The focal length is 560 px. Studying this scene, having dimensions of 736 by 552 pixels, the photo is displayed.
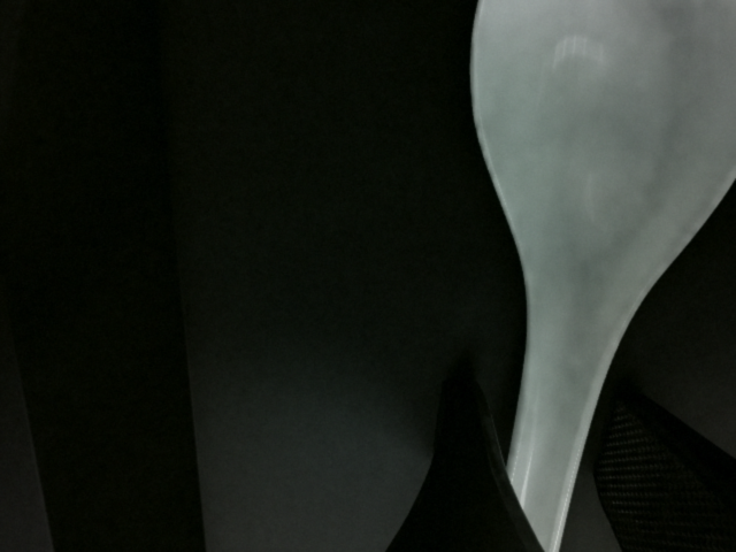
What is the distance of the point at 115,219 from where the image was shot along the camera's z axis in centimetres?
9.8

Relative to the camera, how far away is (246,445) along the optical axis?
123mm

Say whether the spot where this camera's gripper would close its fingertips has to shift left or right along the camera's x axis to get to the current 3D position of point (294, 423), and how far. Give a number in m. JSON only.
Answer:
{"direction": "left", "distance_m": 0.052}

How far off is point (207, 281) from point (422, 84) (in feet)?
0.182

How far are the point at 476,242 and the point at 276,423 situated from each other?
5.7 centimetres

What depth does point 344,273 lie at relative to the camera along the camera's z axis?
111 millimetres

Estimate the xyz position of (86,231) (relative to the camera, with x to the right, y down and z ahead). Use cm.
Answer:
(-4.7, -0.7, 9.4)

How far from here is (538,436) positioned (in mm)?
113

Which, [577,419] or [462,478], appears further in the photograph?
[577,419]

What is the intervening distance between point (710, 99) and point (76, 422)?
0.113 m

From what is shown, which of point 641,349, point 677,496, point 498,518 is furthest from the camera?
point 641,349

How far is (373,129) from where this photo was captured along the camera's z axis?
103 mm

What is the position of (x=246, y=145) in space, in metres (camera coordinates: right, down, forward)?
(-0.022, -0.024, 0.104)

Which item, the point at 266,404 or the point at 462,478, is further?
the point at 266,404

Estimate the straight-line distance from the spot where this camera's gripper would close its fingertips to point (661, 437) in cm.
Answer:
2.7

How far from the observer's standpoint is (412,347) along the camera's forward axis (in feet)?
0.379

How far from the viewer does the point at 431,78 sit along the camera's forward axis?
10.0 cm

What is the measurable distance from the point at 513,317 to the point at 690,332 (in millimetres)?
36

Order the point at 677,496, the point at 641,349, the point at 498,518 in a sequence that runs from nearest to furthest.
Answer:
the point at 498,518 → the point at 677,496 → the point at 641,349

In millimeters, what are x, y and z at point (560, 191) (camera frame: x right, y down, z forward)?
(35, -15, 103)

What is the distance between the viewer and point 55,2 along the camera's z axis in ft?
0.278

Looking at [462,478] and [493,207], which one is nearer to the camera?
[462,478]

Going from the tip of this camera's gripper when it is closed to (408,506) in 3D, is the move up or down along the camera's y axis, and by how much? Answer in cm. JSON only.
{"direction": "down", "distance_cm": 2.1}

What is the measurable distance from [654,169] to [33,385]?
0.107 meters

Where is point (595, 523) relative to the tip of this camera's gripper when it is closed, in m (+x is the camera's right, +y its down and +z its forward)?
(0.015, 0.025, 0.008)

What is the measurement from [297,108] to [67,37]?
0.037m

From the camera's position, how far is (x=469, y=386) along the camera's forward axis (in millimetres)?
112
